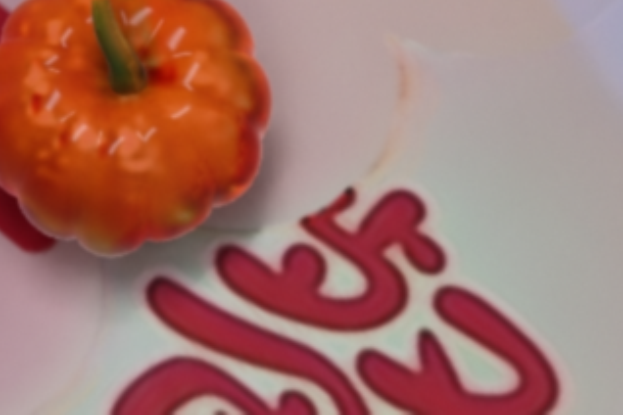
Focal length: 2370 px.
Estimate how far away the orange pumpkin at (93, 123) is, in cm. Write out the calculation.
True span ≈ 8.7 cm
Edge pixels: (2, 185), (246, 22)
Apparent span = √((246 - 2)² + (185 - 22)²) = 293 px
Depth = focal length · true span / apparent span = 2370 · 8.7 / 293 = 70.4 cm
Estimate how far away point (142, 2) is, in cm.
69.4
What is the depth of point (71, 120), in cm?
67.7
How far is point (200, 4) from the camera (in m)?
0.698
